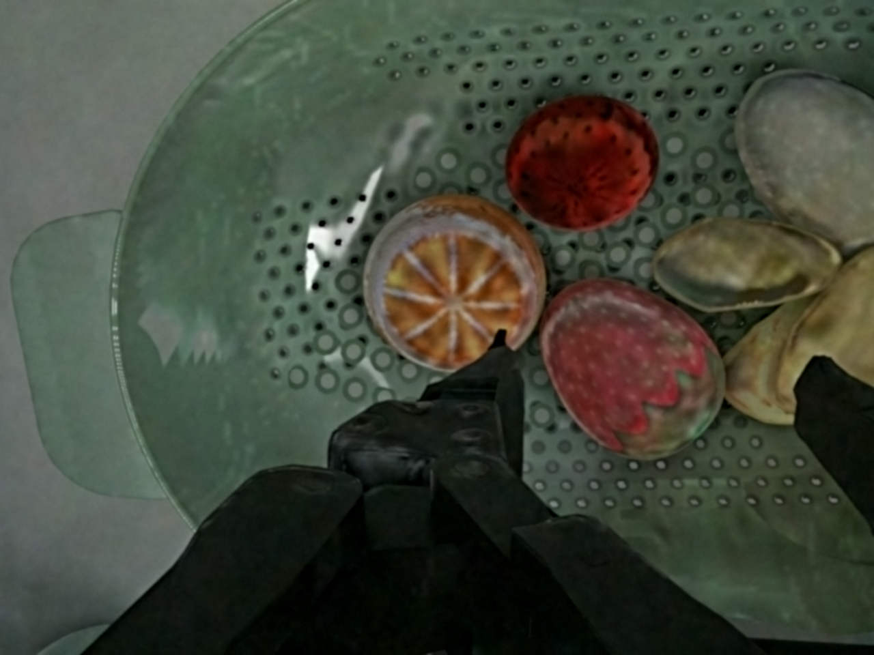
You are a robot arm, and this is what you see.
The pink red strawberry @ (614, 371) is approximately 6.0 cm in width.
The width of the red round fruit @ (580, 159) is 4.5 cm.
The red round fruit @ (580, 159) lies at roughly 23.9 cm from the camera.
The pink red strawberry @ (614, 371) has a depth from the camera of 25.7 cm.
